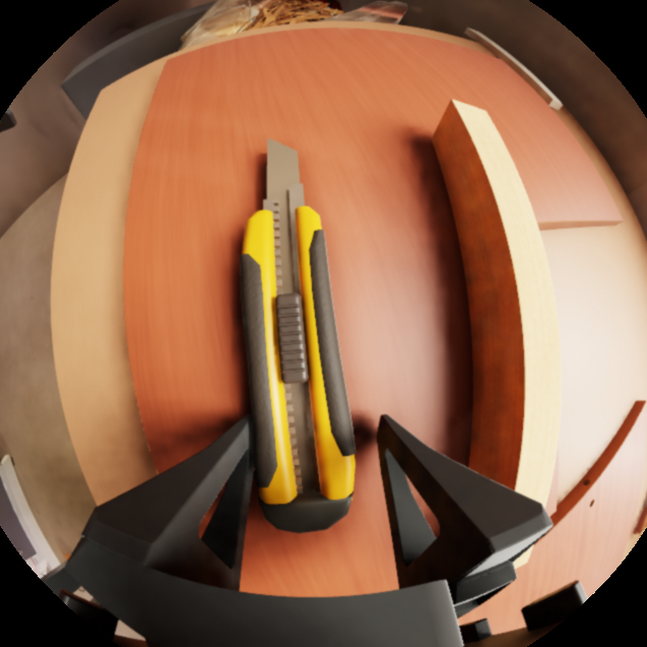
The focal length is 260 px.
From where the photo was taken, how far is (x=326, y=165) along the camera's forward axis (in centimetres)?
13.3

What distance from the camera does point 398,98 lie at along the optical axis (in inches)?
5.93

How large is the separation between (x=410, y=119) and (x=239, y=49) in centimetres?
21.5

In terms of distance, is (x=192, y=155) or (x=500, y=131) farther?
(x=500, y=131)

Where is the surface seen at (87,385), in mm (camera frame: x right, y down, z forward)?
(-157, 41, 122)

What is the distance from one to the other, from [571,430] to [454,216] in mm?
192

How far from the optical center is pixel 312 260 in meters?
0.102

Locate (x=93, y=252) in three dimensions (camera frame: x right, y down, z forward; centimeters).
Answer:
(-16.9, -5.2, 13.7)

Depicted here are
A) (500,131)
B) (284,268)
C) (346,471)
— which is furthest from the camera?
(500,131)

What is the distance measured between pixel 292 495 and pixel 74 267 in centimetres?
21.5

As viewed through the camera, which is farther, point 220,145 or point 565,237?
point 565,237

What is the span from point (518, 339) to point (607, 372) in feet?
0.674

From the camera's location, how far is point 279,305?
0.315 ft

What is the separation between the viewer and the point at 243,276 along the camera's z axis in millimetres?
101

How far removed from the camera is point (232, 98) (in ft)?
0.471

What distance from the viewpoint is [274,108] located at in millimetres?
142

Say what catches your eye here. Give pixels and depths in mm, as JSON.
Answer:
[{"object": "yellow utility knife", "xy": [297, 367], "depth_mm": 94}, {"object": "light wood block", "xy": [477, 173], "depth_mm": 101}]

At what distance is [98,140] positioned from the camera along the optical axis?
0.157 metres
